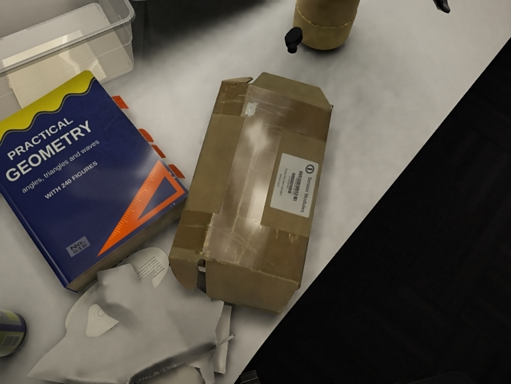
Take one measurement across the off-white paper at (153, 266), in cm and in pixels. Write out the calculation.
True size ~ 5.3 cm
Edges: (131, 255), (166, 273)
Size in the image = sqrt((166 - 131)**2 + (273 - 255)**2) = 39 px
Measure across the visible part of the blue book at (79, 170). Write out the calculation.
True size ~ 24.7 cm
Edges: (31, 103), (136, 249)
Size in the image = sqrt((136 - 31)**2 + (249 - 103)**2) = 180 px
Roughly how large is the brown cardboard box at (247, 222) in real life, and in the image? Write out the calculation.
True size ~ 31.0 cm
Edges: (226, 301), (287, 78)
Size in the image = sqrt((287 - 226)**2 + (301 - 78)**2) = 231 px
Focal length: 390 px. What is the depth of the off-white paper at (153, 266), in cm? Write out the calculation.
Depth = focal length * true size / size in the image = 390 * 5.3 / 39 = 53.0 cm
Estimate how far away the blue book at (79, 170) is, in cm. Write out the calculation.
Depth = focal length * true size / size in the image = 390 * 24.7 / 180 = 53.5 cm
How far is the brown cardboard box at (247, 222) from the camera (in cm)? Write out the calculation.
Depth = focal length * true size / size in the image = 390 * 31.0 / 231 = 52.3 cm
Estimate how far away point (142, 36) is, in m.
0.634
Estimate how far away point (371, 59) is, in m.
0.635
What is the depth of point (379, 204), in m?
1.318
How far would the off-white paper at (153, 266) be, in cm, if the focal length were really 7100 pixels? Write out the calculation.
Depth = focal length * true size / size in the image = 7100 * 5.3 / 39 = 964.9 cm
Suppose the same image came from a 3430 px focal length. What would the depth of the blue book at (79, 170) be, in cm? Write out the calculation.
Depth = focal length * true size / size in the image = 3430 * 24.7 / 180 = 470.7 cm
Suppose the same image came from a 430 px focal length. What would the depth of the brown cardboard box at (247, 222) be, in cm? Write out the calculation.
Depth = focal length * true size / size in the image = 430 * 31.0 / 231 = 57.7 cm
